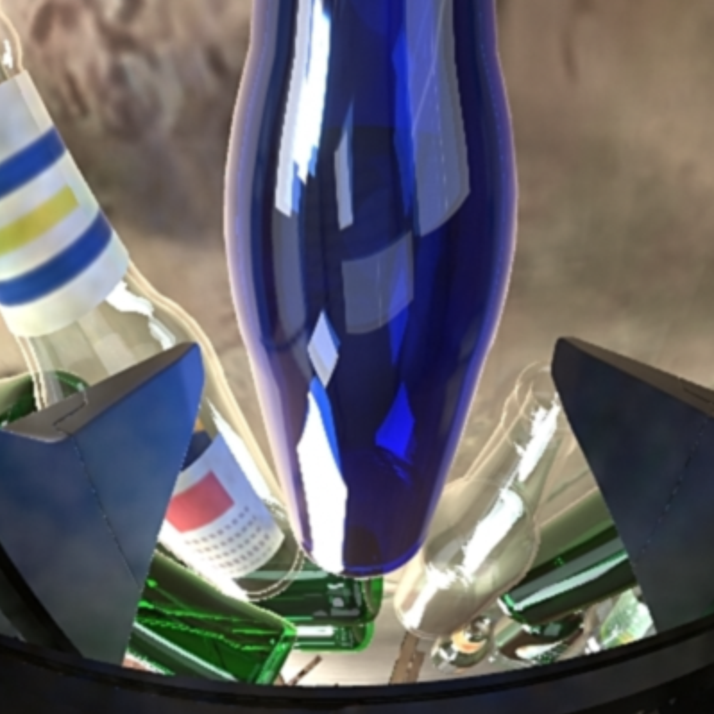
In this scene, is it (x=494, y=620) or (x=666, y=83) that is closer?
(x=666, y=83)

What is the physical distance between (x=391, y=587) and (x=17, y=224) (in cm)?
42.5

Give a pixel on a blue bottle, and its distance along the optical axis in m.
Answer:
[405,321], 0.078 m

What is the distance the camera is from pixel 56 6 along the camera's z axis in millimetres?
81

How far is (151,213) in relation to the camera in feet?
0.429

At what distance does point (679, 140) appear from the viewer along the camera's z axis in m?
0.104

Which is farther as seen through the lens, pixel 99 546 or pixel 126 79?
pixel 126 79

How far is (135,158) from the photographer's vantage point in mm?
117

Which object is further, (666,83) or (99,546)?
(666,83)

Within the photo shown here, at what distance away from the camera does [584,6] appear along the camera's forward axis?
0.082 m

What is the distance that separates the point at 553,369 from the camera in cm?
11.1

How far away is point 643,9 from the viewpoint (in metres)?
0.079

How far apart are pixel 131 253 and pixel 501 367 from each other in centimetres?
14.0

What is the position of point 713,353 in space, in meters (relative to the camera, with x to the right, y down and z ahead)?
(0.156, 0.000, 0.167)

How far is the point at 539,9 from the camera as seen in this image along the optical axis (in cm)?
8.4

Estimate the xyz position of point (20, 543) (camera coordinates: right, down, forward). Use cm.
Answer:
(-4.1, 2.4, 4.5)

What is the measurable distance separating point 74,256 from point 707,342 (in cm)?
22.5

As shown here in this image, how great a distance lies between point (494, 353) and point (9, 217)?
15.8cm
